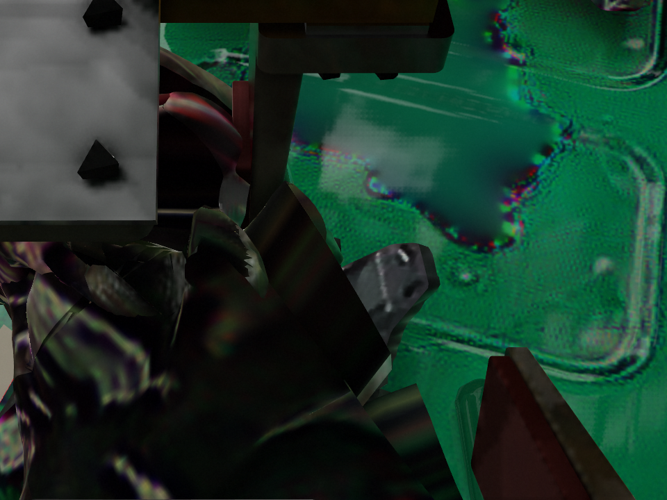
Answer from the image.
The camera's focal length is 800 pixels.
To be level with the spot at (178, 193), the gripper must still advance 1.4 centimetres.
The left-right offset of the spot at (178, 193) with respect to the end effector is 0.5 centimetres left.
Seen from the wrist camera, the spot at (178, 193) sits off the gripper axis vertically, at 3.4 centimetres up.
